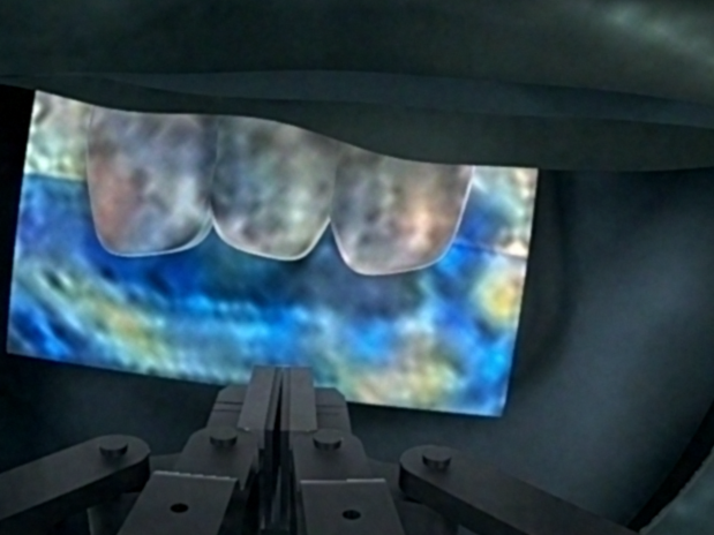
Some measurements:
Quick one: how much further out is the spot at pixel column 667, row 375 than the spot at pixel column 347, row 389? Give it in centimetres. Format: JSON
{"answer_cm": 2.5}
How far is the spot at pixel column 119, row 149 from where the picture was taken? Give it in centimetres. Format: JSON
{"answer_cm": 14.0}
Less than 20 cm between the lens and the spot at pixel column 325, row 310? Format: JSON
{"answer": true}
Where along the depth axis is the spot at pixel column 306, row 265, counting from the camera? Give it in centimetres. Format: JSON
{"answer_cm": 15.7}
